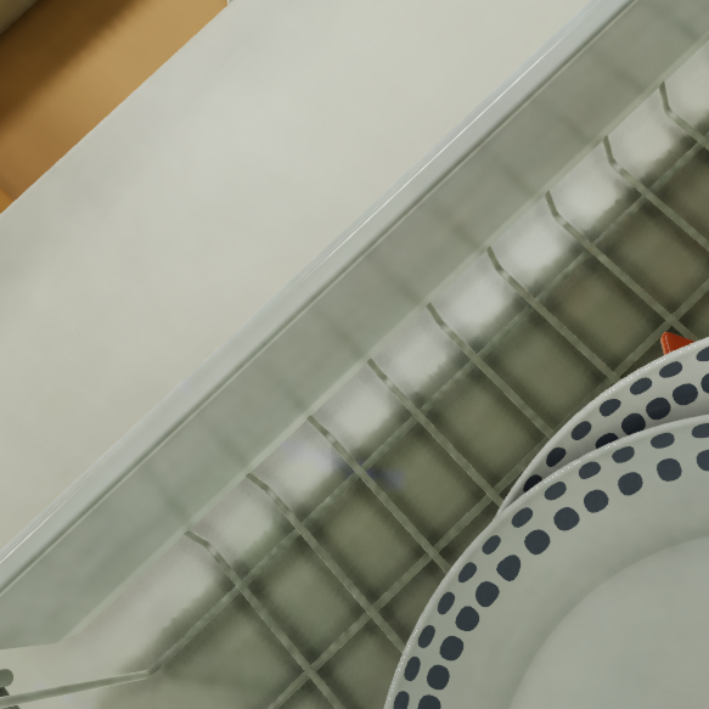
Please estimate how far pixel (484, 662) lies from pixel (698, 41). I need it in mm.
Roughly 264 mm

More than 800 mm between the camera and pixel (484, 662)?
Nope

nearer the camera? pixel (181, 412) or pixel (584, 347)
Pixel (181, 412)

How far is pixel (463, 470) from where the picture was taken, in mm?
Roughly 437 mm

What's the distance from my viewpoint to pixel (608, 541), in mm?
Roughly 345 mm

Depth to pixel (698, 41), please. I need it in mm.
Roughly 421 mm

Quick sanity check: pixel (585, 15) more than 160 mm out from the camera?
Yep

